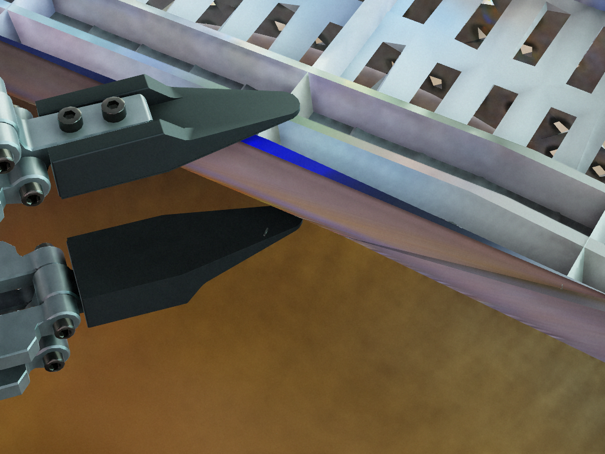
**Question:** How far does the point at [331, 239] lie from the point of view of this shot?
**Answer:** Around 20.0 inches.

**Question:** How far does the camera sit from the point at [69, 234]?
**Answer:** The depth is 20.3 inches.

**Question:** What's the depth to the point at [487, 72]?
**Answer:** Depth: 15.4 inches.

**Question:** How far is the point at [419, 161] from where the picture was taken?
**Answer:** Its depth is about 14.6 inches.

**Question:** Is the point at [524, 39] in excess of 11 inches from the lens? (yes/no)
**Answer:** Yes.

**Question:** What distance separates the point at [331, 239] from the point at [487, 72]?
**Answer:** Straight line: 5.2 inches.

